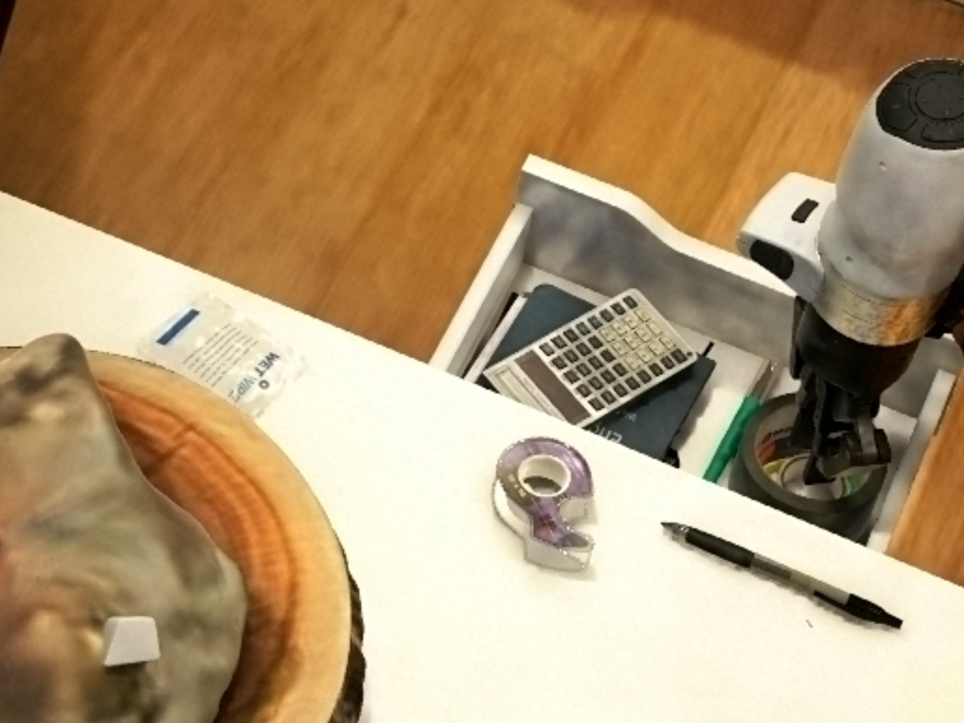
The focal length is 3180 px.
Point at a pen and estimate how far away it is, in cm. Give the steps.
Pixel: (863, 611)
Edges: (661, 522), (901, 625)
Size in pixels = √((901 - 661)² + (625 - 522)²) = 261 px
Physical size ≈ 14.4 cm
Depth = focal length · physical size / size in pixels = 3180 · 14.4 / 261 = 175.4 cm
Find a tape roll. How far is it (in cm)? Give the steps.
Pixel: (519, 508)
Edges: (543, 436), (543, 568)
Size in pixels = 568 - 436 = 132 px
Physical size ≈ 7.6 cm
Depth = focal length · physical size / size in pixels = 3180 · 7.6 / 132 = 183.1 cm
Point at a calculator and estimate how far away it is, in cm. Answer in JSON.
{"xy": [648, 351], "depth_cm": 211.7}
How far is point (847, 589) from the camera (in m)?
1.77
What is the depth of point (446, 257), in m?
2.83
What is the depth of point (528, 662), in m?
1.71
